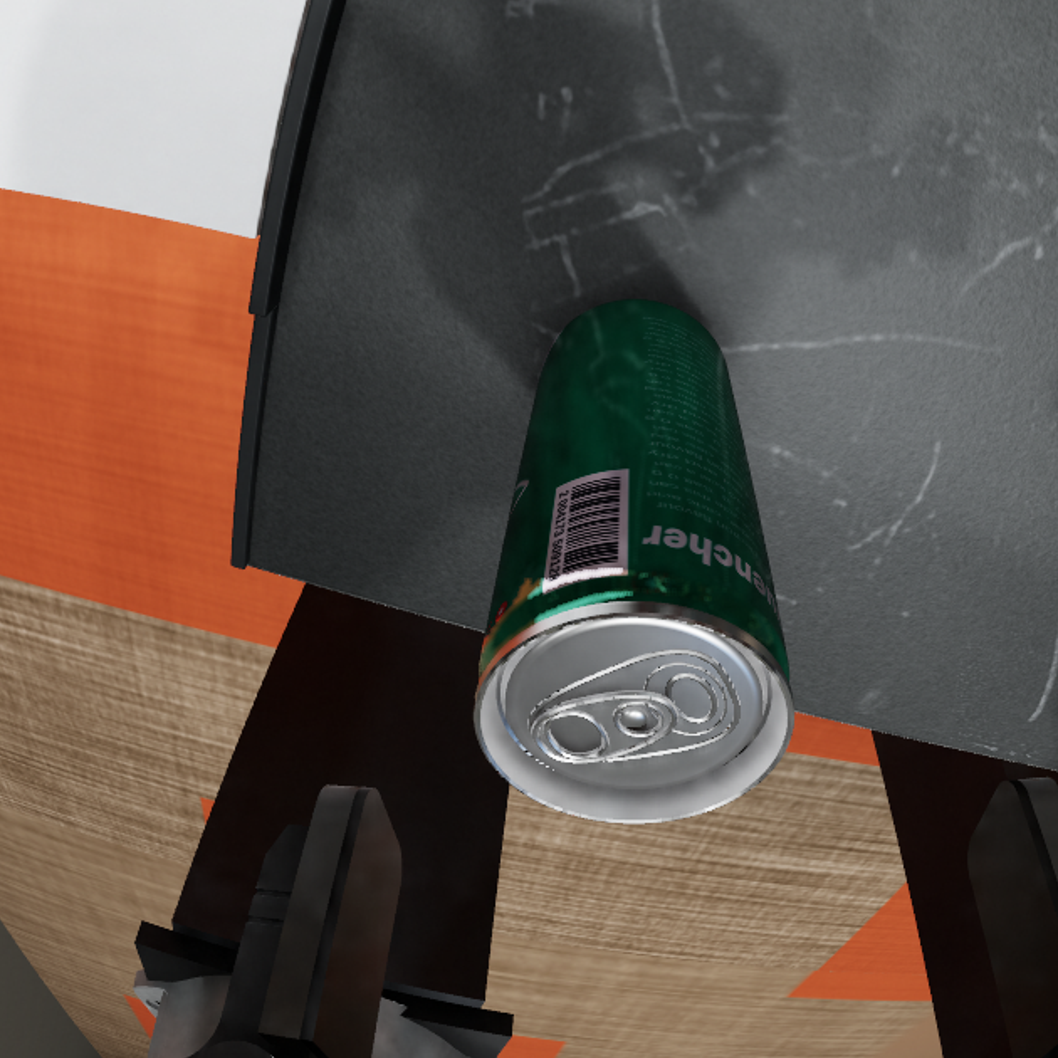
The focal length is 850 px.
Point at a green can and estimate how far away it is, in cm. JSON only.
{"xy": [647, 450], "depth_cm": 15.2}
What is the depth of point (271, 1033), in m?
0.077
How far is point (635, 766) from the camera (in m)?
0.146
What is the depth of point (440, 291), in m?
0.221
